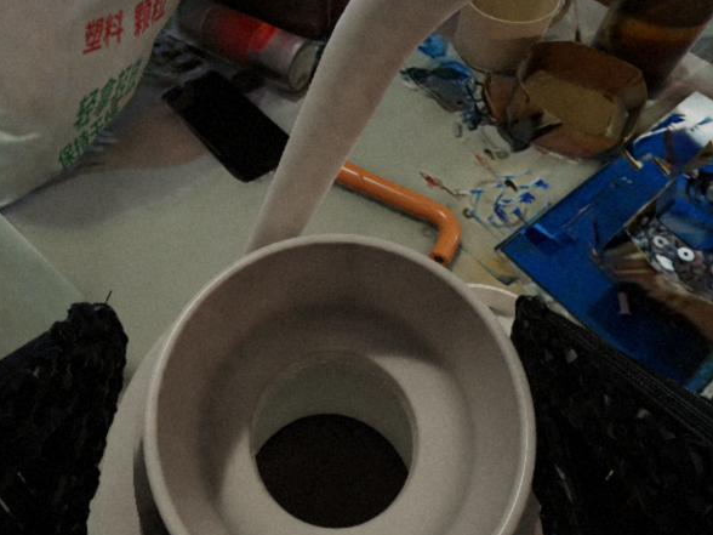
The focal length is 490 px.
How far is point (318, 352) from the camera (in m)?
0.133
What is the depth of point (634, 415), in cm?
6.4
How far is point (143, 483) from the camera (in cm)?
11.3
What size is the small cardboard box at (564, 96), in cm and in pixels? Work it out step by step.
True span ≈ 14.1 cm
Opposite edges: (515, 77), (637, 125)
Apparent span = √((637 − 515)² + (125 − 77)²) = 131 px
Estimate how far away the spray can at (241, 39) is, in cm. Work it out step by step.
True span ≈ 5.9 cm
Opposite edges: (231, 63), (251, 17)
Apparent span = √((251 − 231)² + (63 − 17)²) = 50 px
Depth = focal length × true span ÷ apparent span = 490 × 5.9 ÷ 50 = 57.8 cm
